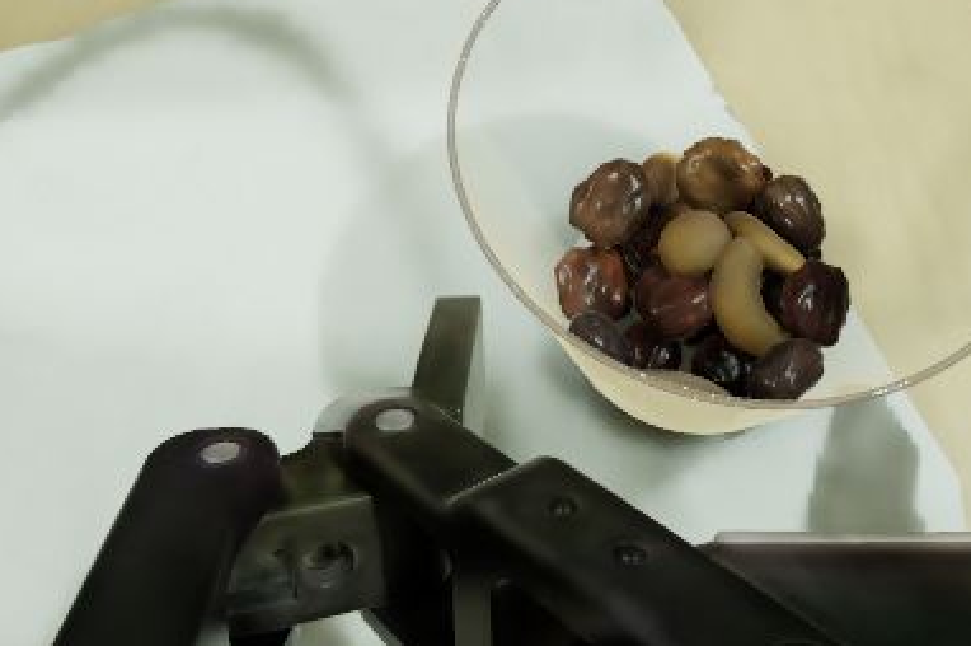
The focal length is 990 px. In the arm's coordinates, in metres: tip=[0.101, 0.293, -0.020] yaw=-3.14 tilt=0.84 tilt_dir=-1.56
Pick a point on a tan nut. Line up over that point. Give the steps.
Tan nut: at (685, 247)
Spot straight below the gripper: (721, 347)
Offset right in the picture ≈ -0.007 m
Offset up in the picture ≈ 0.016 m
Picture right, in the arm's axes = (cos(yaw), sin(yaw)) = (cos(-3.14), sin(-3.14)) = (-1.000, -0.002)
Picture up, in the arm's axes = (-sin(yaw), cos(yaw)) = (0.002, -1.000)
Move = offset right × picture right + offset up × picture up = -0.007 × (-1.000, -0.002) + 0.016 × (0.002, -1.000) = (0.007, -0.016) m
New position = tip + move = (0.101, 0.293) + (0.007, -0.016) = (0.108, 0.277) m
Distance to move = √(0.007² + (-0.016)²) = 0.017 m
Lined up before the move (within 0.02 m)? 0.017 < 0.02, so yes
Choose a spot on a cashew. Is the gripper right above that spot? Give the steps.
Cashew: at (740, 260)
Spot straight below the gripper: (721, 347)
Offset right in the picture ≈ 0.004 m
Offset up in the picture ≈ 0.013 m
Picture right, in the arm's axes = (cos(yaw), sin(yaw)) = (cos(-3.14), sin(-3.14)) = (-1.000, -0.002)
Picture up, in the arm's axes = (-sin(yaw), cos(yaw)) = (0.002, -1.000)
Move = offset right × picture right + offset up × picture up = 0.004 × (-1.000, -0.002) + 0.013 × (0.002, -1.000) = (-0.004, -0.013) m
New position = tip + move = (0.101, 0.293) + (-0.004, -0.013) = (0.097, 0.280) m
Distance to move = √((-0.004)² + (-0.013)²) = 0.014 m
Lined up (within 0.02 m)? 0.014 < 0.02, so yes
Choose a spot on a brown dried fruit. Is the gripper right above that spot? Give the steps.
Brown dried fruit: at (618, 186)
Spot straight below the gripper: (721, 347)
Offset right in the picture ≈ -0.019 m
Offset up in the picture ≈ 0.029 m
Picture right, in the arm's axes = (cos(yaw), sin(yaw)) = (cos(-3.14), sin(-3.14)) = (-1.000, -0.002)
Picture up, in the arm's axes = (-sin(yaw), cos(yaw)) = (0.002, -1.000)
Move = offset right × picture right + offset up × picture up = -0.019 × (-1.000, -0.002) + 0.029 × (0.002, -1.000) = (0.019, -0.029) m
New position = tip + move = (0.101, 0.293) + (0.019, -0.029) = (0.120, 0.264) m
Distance to move = √(0.019² + (-0.029)²) = 0.035 m
Lined up (within 0.02 m)? 0.035 ≥ 0.02, so no
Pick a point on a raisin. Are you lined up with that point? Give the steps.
Raisin: at (789, 204)
Spot straight below the gripper: (721, 347)
Offset right in the picture ≈ 0.014 m
Offset up in the picture ≈ 0.027 m
Picture right, in the arm's axes = (cos(yaw), sin(yaw)) = (cos(-3.14), sin(-3.14)) = (-1.000, -0.002)
Picture up, in the arm's axes = (-sin(yaw), cos(yaw)) = (0.002, -1.000)
Move = offset right × picture right + offset up × picture up = 0.014 × (-1.000, -0.002) + 0.027 × (0.002, -1.000) = (-0.014, -0.027) m
New position = tip + move = (0.101, 0.293) + (-0.014, -0.027) = (0.087, 0.266) m
Distance to move = √((-0.014)² + (-0.027)²) = 0.030 m
Lined up (within 0.02 m)? 0.030 ≥ 0.02, so no
